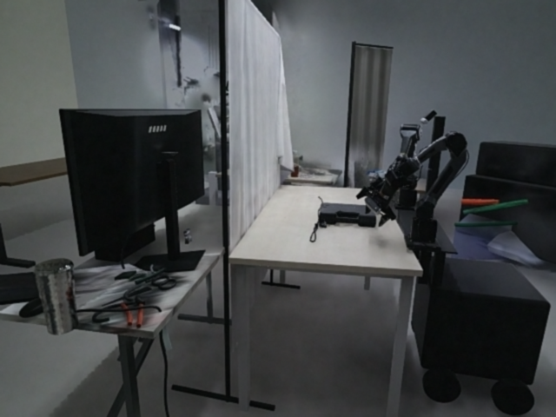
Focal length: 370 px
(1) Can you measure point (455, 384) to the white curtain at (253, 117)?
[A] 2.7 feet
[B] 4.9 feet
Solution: B
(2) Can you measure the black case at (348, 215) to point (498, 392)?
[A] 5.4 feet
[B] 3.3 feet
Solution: B
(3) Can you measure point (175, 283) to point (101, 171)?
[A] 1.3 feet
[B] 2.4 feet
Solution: A
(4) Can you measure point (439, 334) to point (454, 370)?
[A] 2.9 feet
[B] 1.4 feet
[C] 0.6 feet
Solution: C
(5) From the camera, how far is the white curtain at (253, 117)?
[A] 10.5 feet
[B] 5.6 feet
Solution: B
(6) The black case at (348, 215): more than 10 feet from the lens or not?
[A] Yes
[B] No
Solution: B
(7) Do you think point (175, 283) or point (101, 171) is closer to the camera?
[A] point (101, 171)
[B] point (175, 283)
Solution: A
